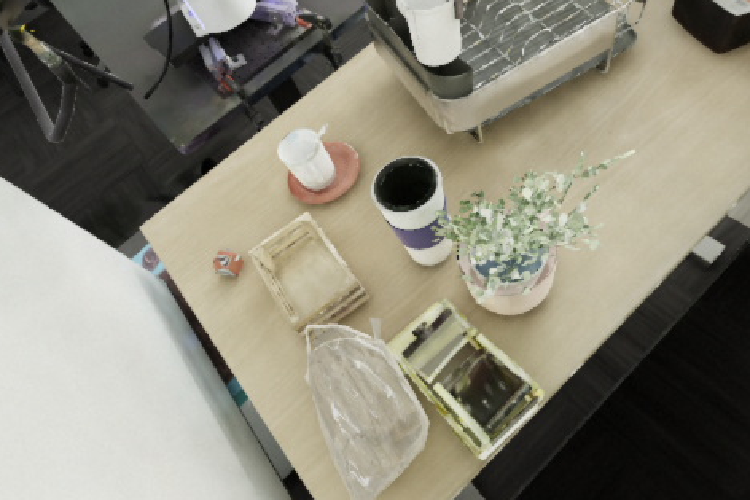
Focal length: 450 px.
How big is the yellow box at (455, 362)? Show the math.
Actual span ≈ 17.6 cm
Edges: (418, 318), (514, 430)
Apparent span = √((514 − 418)² + (430 − 318)²) = 148 px
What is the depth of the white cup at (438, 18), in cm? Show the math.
Actual span ≈ 6.3 cm
Edges: (409, 30), (455, 12)
Apparent span = √((455 − 409)² + (30 − 12)²) = 49 px
Depth = focal length × actual span / apparent span = 450 × 6.3 / 49 = 57.9 cm
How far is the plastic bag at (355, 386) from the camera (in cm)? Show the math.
Actual span ≈ 19.4 cm
Edges: (327, 324), (398, 477)
Apparent span = √((398 − 327)² + (477 − 324)²) = 169 px
Depth = focal length × actual span / apparent span = 450 × 19.4 / 169 = 51.7 cm
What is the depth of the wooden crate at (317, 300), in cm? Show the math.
Actual span ≈ 16.9 cm
Edges: (274, 234), (336, 321)
Apparent span = √((336 − 274)² + (321 − 234)²) = 107 px
Depth = focal length × actual span / apparent span = 450 × 16.9 / 107 = 71.1 cm
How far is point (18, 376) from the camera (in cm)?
40.9
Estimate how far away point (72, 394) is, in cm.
45.4
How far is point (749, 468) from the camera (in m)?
1.11
